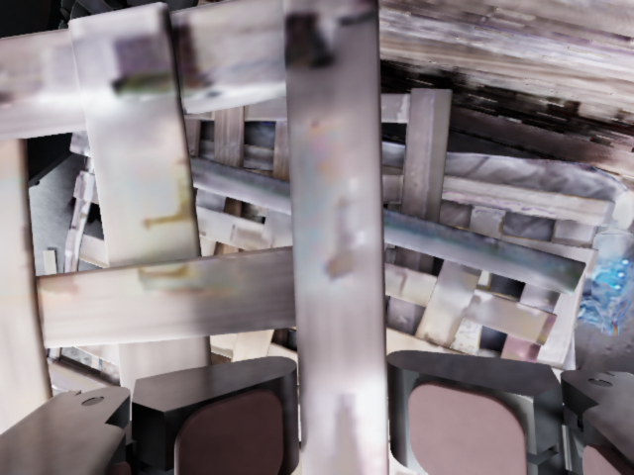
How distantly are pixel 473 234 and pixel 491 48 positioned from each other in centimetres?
17.1

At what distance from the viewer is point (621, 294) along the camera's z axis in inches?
17.07

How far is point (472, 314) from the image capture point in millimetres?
273

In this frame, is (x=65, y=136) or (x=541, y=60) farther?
(x=65, y=136)

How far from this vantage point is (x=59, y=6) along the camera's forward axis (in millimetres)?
367

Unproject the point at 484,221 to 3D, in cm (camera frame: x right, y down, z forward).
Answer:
(17.4, -1.7, 28.9)

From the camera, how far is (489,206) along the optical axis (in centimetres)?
28.4

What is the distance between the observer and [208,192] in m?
0.303

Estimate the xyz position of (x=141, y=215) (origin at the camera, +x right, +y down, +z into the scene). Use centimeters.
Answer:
(-6.7, -0.8, 10.6)

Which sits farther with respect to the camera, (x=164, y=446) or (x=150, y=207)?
(x=150, y=207)

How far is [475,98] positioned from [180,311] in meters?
0.403

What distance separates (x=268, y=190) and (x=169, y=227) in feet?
0.606

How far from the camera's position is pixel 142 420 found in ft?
0.255

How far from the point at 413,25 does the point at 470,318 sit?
278mm

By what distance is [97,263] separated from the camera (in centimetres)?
33.0

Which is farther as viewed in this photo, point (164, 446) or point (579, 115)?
point (579, 115)

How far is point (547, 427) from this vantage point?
7.8 cm

